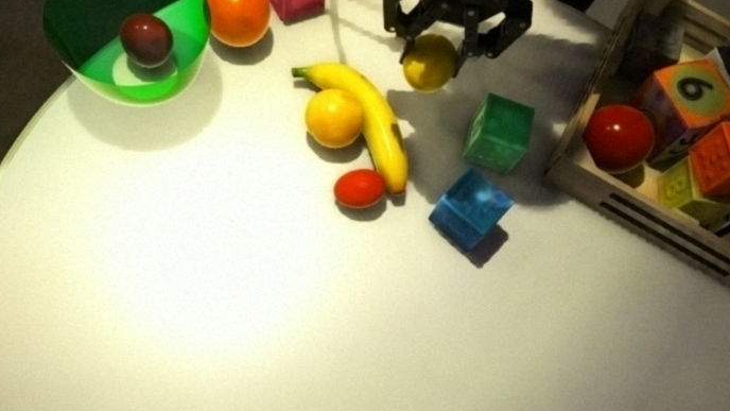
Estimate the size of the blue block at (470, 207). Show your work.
True size ~ 7.1 cm
Edges: (446, 234), (493, 183)
Size in the image = sqrt((493 - 446)**2 + (234 - 183)**2) = 69 px
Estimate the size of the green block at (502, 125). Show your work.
True size ~ 7.4 cm
Edges: (489, 166), (511, 100)
Size in the image = sqrt((511 - 489)**2 + (166 - 100)**2) = 70 px
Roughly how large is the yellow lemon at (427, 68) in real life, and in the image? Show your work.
True size ~ 5.9 cm
Edges: (415, 90), (445, 37)
Size in the image = sqrt((445 - 415)**2 + (90 - 37)**2) = 61 px
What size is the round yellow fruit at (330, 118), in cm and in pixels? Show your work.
True size ~ 6.1 cm
Edges: (304, 118), (363, 118)
Size in the image = 363 - 304 = 59 px
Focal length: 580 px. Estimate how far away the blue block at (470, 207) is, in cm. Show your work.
Depth = focal length * true size / size in the image = 580 * 7.1 / 69 = 59.7 cm
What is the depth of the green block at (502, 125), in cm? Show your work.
Depth = focal length * true size / size in the image = 580 * 7.4 / 70 = 61.3 cm
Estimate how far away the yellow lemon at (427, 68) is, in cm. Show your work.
Depth = focal length * true size / size in the image = 580 * 5.9 / 61 = 56.1 cm
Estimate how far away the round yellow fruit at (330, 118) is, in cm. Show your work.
Depth = focal length * true size / size in the image = 580 * 6.1 / 59 = 60.0 cm
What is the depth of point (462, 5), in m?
0.519
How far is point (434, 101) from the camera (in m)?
0.668
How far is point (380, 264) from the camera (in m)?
0.592
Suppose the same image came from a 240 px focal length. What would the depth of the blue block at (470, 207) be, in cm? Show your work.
Depth = focal length * true size / size in the image = 240 * 7.1 / 69 = 24.7 cm
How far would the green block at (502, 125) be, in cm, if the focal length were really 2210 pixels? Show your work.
Depth = focal length * true size / size in the image = 2210 * 7.4 / 70 = 233.6 cm
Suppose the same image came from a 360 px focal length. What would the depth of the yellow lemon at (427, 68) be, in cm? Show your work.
Depth = focal length * true size / size in the image = 360 * 5.9 / 61 = 34.8 cm
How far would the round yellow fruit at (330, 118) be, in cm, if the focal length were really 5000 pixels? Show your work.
Depth = focal length * true size / size in the image = 5000 * 6.1 / 59 = 516.9 cm
